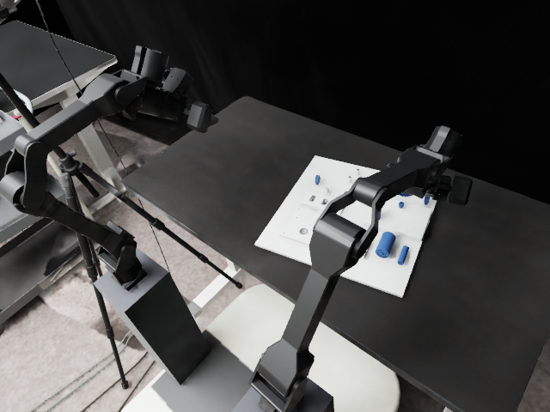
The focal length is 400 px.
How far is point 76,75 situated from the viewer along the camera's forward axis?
192.3cm

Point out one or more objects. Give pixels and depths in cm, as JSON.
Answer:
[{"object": "large blue cylinder", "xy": [387, 246], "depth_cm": 94.5}, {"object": "light stand", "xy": [70, 189], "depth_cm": 123.1}]

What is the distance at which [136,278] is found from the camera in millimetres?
997

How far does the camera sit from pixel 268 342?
1.355 m

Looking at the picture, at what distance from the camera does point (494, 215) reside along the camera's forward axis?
40.22 inches

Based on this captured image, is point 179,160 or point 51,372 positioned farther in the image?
point 51,372

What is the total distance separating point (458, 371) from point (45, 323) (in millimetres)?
1808

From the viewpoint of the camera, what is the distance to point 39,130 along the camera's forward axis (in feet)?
2.330

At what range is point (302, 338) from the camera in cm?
64.8

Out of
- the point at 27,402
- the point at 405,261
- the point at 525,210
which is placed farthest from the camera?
the point at 27,402

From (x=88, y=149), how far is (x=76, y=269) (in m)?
0.642

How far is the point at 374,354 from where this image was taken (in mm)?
820

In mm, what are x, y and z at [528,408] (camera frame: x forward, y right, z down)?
(1389, 876, 703)

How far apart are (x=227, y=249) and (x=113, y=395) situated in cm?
98.9

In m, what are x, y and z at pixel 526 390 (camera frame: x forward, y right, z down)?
(1.428, 0.895, 0.659)

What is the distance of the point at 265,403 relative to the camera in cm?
70.2

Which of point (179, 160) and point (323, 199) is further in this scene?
point (179, 160)

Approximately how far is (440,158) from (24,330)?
1.949 metres
